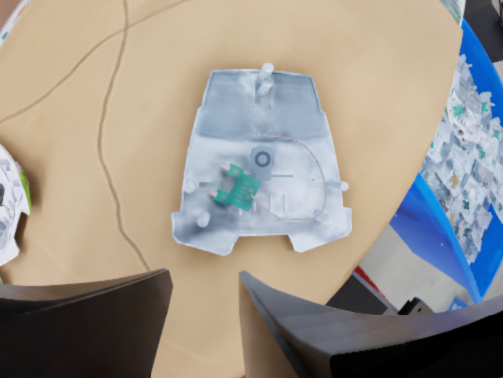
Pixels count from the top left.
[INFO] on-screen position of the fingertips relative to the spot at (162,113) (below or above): below
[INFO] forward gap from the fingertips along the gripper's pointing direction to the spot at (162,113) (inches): 3
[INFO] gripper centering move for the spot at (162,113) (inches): left: 1, then up: 2
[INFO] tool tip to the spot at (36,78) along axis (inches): 4
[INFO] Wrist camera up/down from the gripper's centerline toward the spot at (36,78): up
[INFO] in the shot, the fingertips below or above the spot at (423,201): below
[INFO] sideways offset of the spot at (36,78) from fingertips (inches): left: 6
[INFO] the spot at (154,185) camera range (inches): 6
